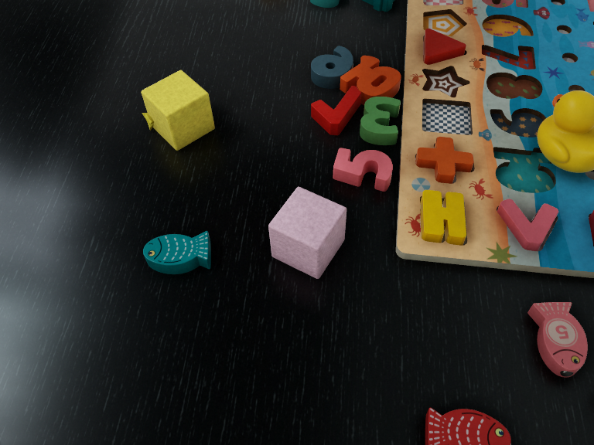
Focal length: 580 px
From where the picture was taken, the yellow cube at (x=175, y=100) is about 394 millimeters away.
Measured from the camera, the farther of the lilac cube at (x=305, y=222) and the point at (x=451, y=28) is the point at (x=451, y=28).
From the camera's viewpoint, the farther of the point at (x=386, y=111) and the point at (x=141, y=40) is the point at (x=141, y=40).
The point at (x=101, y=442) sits 296 millimeters from the camera.
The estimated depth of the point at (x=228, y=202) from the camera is 386 millimeters.
